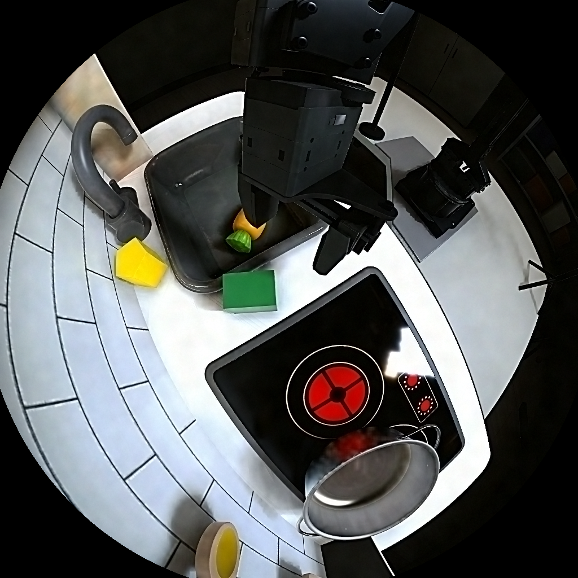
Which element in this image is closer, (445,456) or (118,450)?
(118,450)

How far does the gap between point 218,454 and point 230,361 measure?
0.10 m

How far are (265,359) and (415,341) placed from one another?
0.14 metres

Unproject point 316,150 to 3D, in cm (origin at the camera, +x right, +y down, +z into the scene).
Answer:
(1.0, -5.0, 6.5)

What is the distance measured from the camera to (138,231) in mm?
177

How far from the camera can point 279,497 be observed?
0.464 ft

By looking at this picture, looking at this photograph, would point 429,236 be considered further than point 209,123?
Yes

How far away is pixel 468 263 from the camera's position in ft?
1.11

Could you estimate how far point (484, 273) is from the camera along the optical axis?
1.105 feet

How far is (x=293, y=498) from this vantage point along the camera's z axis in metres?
0.14

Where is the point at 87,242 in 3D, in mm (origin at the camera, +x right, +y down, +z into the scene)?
(-180, -42, 124)

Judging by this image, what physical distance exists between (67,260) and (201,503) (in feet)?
0.65

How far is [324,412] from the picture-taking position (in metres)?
0.16

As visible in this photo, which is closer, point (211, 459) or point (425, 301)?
point (211, 459)

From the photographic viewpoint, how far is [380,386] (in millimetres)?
168

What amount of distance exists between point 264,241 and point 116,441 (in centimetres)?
25.3

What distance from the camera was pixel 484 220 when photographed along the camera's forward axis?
1.219ft
